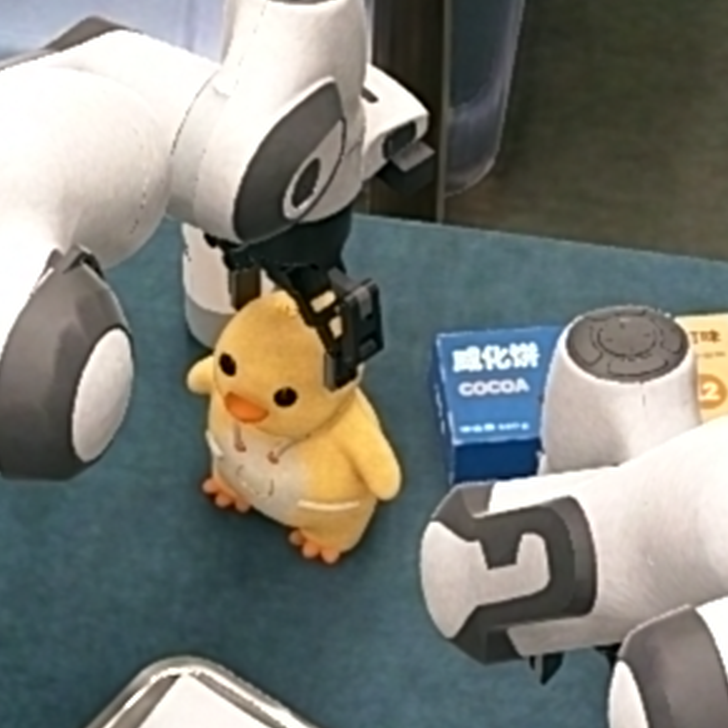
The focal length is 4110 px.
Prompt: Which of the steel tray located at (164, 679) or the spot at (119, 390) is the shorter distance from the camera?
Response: the spot at (119, 390)

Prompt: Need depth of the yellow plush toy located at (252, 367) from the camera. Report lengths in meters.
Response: 2.64 m

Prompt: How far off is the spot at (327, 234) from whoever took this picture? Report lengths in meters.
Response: 2.54 m

